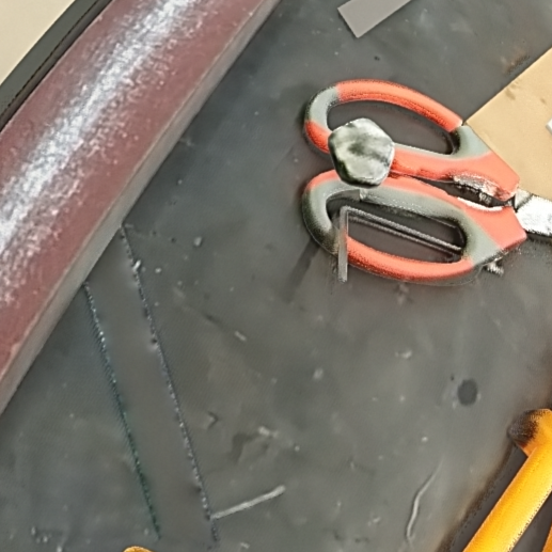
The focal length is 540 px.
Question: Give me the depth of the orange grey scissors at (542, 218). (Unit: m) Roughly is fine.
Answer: That's 0.24 metres.

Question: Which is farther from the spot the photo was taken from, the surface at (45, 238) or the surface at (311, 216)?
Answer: It would be the surface at (311, 216).

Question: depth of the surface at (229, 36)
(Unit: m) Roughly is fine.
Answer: About 0.20 metres.

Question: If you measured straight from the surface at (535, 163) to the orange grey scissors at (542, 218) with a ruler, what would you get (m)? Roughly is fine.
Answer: About 0.03 metres, straight-line.

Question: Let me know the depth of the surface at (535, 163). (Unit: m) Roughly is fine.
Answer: Depth: 0.25 metres.

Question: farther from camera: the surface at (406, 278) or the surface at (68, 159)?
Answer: I think the surface at (406, 278).

